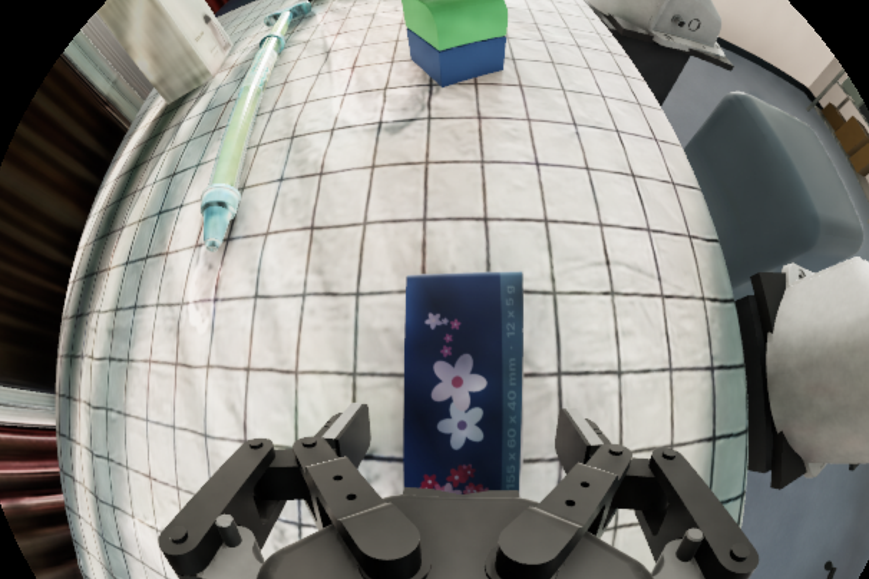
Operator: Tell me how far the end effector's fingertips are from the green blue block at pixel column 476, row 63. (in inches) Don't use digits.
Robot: Eleven inches.
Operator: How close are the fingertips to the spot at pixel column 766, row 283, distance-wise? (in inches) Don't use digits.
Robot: Ten inches.
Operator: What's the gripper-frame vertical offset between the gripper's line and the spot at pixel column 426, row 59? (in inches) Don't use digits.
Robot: Ten inches up.
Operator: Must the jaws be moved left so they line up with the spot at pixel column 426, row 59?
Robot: Yes.
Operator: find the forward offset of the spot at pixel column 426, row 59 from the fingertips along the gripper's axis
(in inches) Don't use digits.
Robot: Four inches.
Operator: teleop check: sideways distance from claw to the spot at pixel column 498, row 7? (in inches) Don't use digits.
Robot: One inch right.
